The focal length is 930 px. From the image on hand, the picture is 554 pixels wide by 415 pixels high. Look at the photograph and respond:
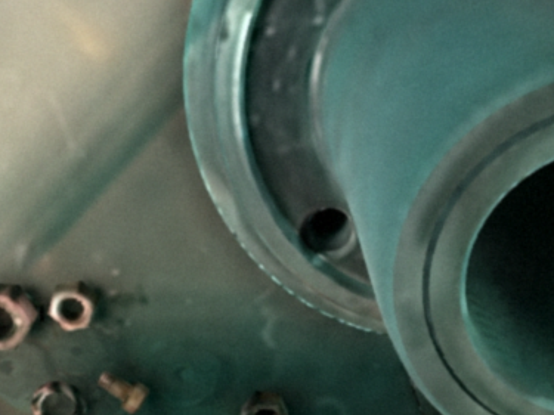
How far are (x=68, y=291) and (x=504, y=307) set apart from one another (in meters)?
0.097

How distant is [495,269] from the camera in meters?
0.122

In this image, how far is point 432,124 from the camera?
0.087 m

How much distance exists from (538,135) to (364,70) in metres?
0.041

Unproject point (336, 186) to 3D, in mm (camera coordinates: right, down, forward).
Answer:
(10, -3, 156)

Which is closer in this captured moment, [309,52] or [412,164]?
[412,164]

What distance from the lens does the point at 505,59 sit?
0.087m

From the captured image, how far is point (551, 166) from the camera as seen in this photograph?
14.3cm

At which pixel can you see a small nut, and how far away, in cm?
(259, 396), 19.2 cm

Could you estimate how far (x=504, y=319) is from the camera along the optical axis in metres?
0.108

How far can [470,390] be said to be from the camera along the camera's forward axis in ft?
0.305

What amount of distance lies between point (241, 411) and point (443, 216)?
0.386 feet

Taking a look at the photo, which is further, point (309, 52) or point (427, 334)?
point (309, 52)

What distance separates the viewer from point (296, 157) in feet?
0.505

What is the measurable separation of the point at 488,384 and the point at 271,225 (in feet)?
0.221

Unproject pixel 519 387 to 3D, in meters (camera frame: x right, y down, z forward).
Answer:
(0.024, 0.018, 0.093)

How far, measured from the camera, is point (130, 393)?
7.41 inches
